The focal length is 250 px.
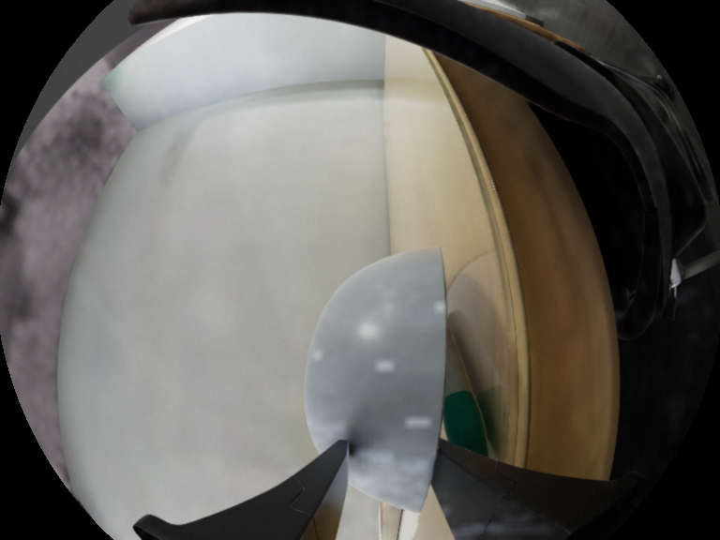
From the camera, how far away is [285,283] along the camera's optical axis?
2.292 ft

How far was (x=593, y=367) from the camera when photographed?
84 millimetres

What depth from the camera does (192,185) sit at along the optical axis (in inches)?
33.93

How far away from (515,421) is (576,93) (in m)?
0.154

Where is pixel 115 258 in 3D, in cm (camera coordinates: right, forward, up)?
(-111.0, 76.1, 5.3)

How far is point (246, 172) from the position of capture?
860mm

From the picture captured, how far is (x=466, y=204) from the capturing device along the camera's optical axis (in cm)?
15.3

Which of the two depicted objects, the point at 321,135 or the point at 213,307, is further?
the point at 321,135

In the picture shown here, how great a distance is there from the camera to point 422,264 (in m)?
0.111

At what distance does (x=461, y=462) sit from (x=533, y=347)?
0.066m

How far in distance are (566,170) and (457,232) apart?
100mm

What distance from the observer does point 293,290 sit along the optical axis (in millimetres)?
691

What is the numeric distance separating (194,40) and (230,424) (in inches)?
66.41

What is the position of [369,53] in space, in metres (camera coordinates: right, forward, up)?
(0.049, 0.930, 1.076)

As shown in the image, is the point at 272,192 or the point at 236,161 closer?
the point at 272,192

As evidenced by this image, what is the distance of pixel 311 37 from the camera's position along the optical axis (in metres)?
0.827

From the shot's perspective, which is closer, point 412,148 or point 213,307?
point 412,148
